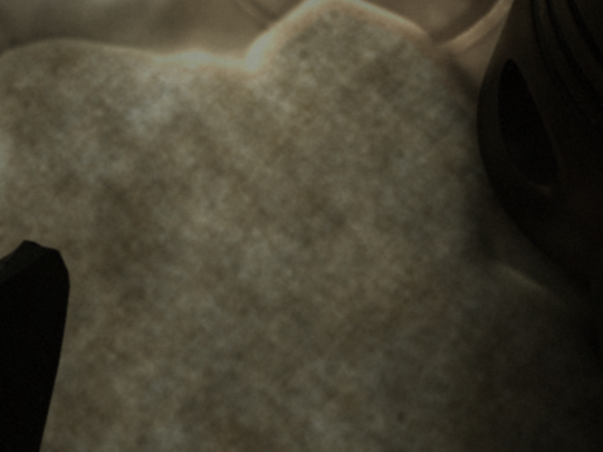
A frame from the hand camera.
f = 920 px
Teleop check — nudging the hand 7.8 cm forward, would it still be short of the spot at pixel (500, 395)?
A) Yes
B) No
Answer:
B)
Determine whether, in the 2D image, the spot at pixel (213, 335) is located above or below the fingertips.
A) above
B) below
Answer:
B)
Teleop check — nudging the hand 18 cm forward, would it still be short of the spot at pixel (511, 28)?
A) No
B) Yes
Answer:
A)
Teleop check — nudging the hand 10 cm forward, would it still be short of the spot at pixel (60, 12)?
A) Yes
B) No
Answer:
A)
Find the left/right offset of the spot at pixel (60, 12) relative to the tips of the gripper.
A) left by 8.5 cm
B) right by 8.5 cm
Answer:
A)
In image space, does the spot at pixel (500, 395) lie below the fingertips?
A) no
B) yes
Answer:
B)
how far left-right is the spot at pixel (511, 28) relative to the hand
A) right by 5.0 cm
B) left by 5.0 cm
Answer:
A)
